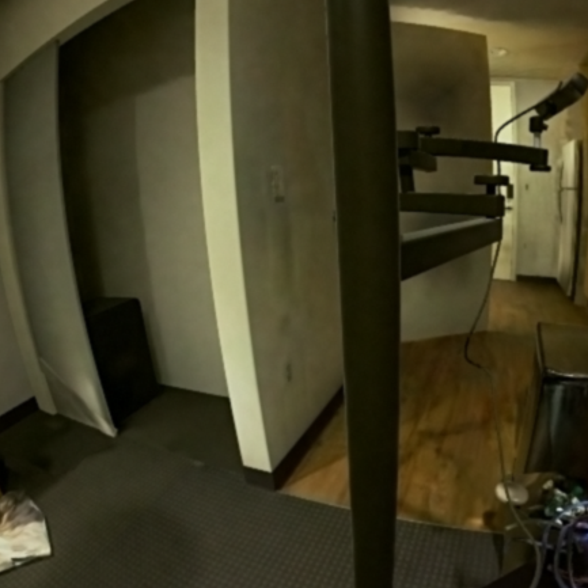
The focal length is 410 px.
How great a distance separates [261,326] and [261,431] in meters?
0.396

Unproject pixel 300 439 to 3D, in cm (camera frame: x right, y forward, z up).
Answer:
(2.3, 174.4, -63.8)

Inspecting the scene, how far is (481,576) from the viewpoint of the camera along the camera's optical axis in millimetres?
979

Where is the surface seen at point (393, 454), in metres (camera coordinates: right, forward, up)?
(0.057, 0.222, -0.093)

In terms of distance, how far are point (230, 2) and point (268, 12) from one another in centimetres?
24.7

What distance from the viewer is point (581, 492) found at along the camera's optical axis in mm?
842

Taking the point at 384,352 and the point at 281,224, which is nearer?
the point at 384,352

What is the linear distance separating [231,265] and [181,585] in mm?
1077

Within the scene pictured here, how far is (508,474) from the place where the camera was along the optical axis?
1.380 m

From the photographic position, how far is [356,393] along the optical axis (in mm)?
213

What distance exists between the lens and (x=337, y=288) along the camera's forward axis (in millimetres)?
2069

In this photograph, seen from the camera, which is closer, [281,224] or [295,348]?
[281,224]

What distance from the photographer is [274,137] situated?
4.740 ft

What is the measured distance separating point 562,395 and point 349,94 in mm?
1102

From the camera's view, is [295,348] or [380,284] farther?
[295,348]

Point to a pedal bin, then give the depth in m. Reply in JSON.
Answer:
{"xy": [583, 424], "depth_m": 0.908}

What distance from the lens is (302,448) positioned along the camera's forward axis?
1758mm

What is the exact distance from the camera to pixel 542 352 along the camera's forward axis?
3.535ft
